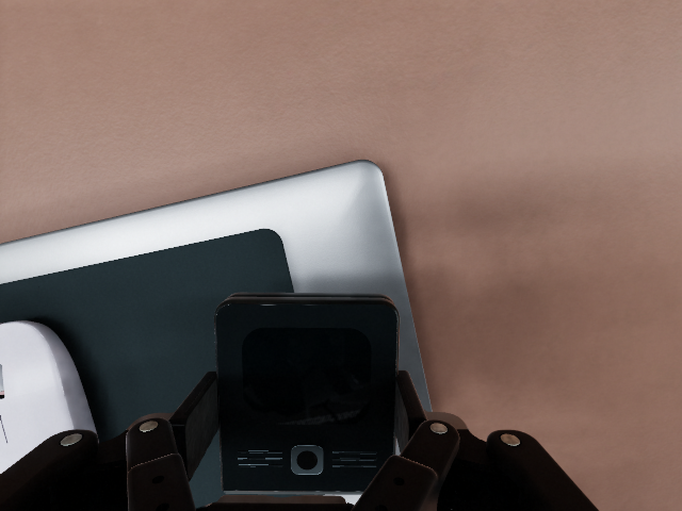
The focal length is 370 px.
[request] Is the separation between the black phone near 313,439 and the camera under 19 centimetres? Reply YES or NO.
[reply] YES
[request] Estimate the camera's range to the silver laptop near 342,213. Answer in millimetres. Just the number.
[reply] 198
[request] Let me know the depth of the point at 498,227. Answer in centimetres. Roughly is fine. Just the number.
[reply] 21
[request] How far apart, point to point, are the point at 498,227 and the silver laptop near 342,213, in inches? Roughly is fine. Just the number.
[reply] 4
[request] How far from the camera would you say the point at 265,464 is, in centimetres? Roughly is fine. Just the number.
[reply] 15
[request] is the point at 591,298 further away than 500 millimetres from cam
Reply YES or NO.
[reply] NO
